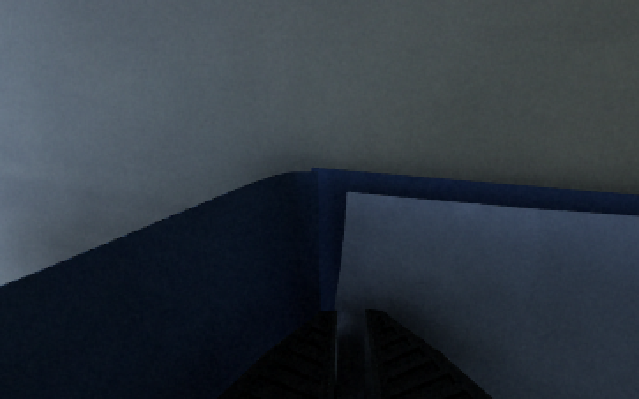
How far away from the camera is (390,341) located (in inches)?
3.70

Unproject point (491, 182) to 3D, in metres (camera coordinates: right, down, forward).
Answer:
(0.043, -0.004, 0.104)

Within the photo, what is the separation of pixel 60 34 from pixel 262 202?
0.10 metres

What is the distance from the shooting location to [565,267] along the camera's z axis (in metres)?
0.10

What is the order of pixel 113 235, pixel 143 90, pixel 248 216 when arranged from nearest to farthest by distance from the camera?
pixel 248 216 → pixel 143 90 → pixel 113 235

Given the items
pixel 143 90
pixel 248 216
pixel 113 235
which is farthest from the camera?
pixel 113 235

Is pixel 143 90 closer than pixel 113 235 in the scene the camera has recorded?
Yes

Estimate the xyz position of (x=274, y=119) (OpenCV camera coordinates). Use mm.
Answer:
(-13, -23, 125)

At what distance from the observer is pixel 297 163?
0.13 metres

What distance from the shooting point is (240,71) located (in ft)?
0.41

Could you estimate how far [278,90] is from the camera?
0.399ft

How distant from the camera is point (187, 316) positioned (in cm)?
9.2

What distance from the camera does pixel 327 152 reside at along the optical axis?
0.397 ft

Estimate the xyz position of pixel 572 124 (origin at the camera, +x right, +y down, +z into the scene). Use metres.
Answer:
(0.058, -0.017, 0.095)

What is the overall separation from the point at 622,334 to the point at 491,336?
30 mm

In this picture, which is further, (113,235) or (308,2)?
(113,235)

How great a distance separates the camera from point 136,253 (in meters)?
0.08

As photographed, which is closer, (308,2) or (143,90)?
(308,2)

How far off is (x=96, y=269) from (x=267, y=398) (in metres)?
0.04

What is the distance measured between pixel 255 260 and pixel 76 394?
0.05 metres

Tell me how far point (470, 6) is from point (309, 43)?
4.1 centimetres

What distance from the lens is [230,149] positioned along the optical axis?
134 mm

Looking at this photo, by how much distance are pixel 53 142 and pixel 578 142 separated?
0.566 feet
